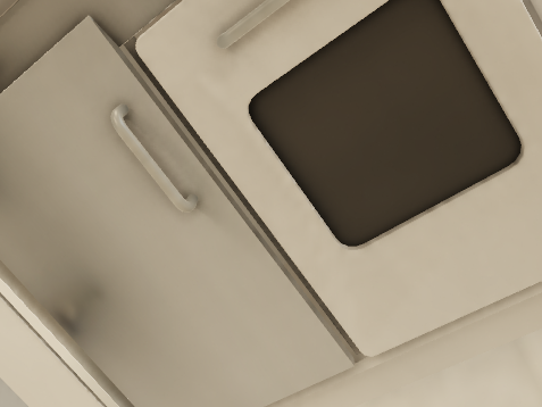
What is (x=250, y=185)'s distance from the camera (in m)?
0.480

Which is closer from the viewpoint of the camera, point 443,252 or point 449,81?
point 449,81

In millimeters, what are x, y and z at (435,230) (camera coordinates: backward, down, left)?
(-485, 22, -128)

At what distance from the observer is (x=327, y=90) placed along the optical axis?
1.484ft

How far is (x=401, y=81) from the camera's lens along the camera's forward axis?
44.7 centimetres

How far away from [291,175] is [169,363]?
22.3 centimetres

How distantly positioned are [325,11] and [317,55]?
0.101 feet

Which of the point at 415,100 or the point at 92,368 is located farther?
the point at 92,368

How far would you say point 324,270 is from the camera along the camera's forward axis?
0.505 meters

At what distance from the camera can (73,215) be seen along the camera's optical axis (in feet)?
1.643

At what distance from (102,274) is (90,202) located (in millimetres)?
71

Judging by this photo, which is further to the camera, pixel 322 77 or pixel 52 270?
pixel 52 270

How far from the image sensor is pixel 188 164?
476 mm

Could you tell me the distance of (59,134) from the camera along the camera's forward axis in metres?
0.472

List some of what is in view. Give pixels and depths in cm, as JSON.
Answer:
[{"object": "oven door", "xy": [409, 172], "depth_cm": 47.3}, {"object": "cupboard door", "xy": [110, 227], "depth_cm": 50.3}]

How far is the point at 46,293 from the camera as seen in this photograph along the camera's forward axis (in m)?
0.535

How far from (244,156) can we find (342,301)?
15.4 centimetres

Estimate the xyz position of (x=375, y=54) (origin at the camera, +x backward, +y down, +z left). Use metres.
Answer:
(-0.440, -0.106, -0.073)
